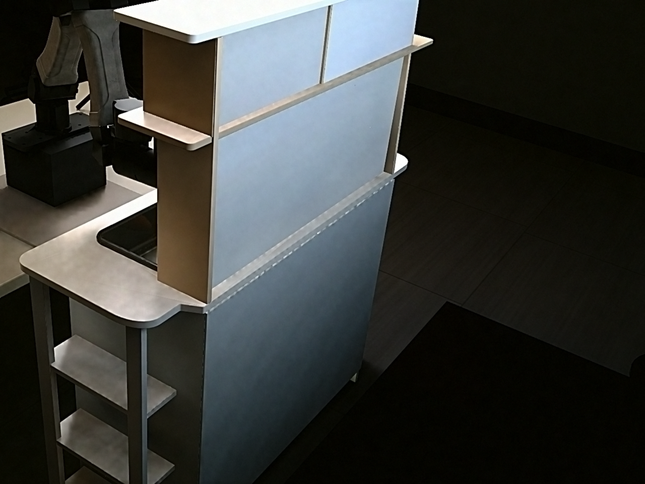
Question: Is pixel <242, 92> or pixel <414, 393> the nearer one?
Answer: pixel <242, 92>

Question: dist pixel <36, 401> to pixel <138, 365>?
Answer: about 2.3 ft

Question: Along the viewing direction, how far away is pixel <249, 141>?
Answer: about 3.6 ft

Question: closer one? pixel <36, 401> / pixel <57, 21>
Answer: pixel <57, 21>

